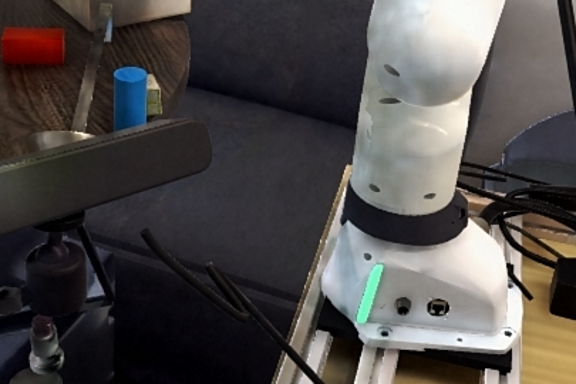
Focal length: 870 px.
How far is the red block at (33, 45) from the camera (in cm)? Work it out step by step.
True span ≈ 6.1 cm
Edge pixels: (1, 45), (63, 45)
Span in pixels = 63 − 1 = 62 px
Distance from the camera = focal length × true span ÷ span in pixels = 870 × 6.1 ÷ 62 = 85.6 cm
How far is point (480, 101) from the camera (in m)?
2.16
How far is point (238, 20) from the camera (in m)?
2.13
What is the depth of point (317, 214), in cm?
183.6
